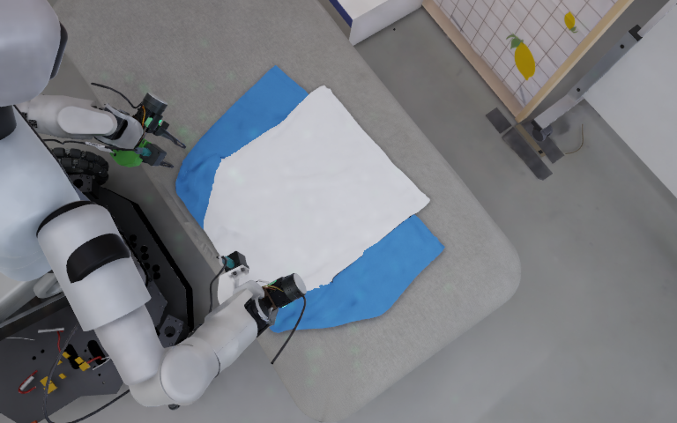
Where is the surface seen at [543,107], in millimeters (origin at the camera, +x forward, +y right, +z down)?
(1696, 607, -309)

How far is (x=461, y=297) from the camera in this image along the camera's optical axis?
115.4 cm

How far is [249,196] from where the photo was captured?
115.3 cm

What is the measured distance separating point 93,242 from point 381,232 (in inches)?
23.74

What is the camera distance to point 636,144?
155.9cm

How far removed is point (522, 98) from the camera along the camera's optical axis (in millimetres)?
1598

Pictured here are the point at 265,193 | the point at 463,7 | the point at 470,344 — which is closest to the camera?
the point at 265,193

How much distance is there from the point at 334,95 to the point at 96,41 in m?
0.531

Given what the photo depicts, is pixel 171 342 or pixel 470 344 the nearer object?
pixel 171 342

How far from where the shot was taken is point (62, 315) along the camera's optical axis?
1.277 meters

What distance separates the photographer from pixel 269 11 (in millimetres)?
1289

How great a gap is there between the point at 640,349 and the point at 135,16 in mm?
1493

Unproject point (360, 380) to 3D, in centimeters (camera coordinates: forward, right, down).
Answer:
(109.9, 4.3, 32.4)

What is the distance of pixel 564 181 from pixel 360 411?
2.797 feet

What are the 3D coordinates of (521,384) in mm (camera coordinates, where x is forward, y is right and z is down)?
(1452, 463, 439)

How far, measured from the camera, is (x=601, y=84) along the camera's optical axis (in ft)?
5.034

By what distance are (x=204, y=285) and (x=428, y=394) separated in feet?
2.044

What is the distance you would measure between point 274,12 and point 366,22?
0.403m

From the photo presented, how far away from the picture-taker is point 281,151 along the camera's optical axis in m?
1.177

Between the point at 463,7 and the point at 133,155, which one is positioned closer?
the point at 133,155

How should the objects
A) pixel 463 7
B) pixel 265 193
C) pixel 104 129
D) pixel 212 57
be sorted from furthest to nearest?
pixel 463 7 > pixel 212 57 > pixel 265 193 > pixel 104 129

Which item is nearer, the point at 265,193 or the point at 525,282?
the point at 265,193

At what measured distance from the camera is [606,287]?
1.550 metres
